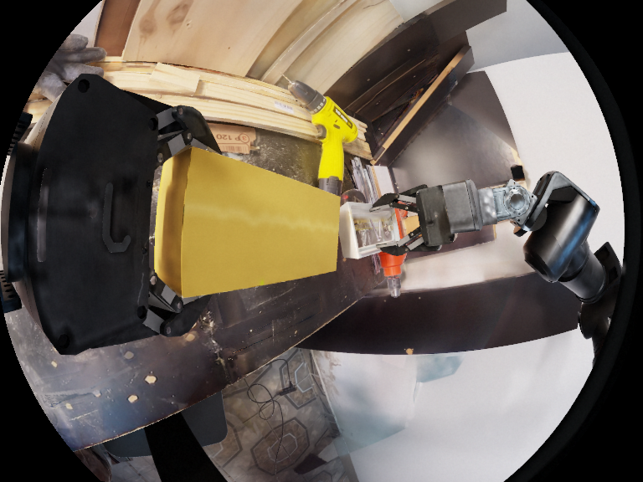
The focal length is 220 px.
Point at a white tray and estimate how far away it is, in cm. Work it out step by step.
Location: (357, 229)
Endpoints: (363, 203), (372, 254)
Size in the image = sqrt((372 - 363)^2 + (254 - 203)^2) = 52 px
Physical size ≈ 7.7 cm
Depth = focal length * physical size / size in the image = 220 * 7.7 / 52 = 32.6 cm
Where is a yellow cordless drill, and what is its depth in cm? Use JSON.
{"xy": [335, 132], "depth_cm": 39.1}
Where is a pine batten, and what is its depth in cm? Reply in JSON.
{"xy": [226, 92], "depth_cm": 25.0}
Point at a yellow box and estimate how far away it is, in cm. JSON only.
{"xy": [233, 219], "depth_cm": 13.1}
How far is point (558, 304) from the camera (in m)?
0.412
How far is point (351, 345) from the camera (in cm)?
83.5
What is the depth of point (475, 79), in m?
0.472
